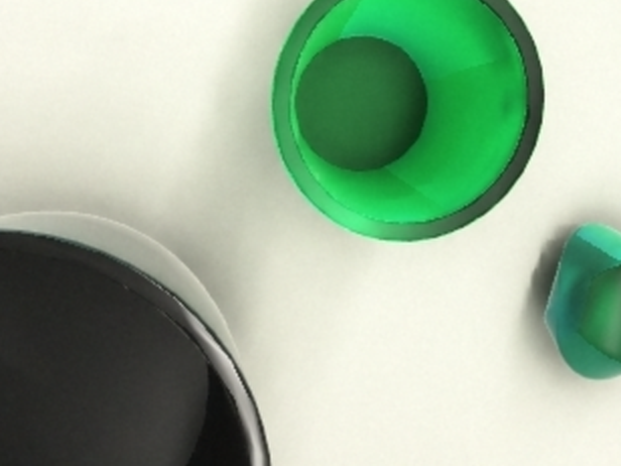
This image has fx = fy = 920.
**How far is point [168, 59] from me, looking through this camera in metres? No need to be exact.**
0.27 metres

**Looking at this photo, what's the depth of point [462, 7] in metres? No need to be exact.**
0.21 metres

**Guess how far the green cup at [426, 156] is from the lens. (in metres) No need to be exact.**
0.26 metres

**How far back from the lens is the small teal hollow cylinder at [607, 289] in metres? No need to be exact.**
0.25 metres

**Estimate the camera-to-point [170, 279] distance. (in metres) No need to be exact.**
0.21 metres

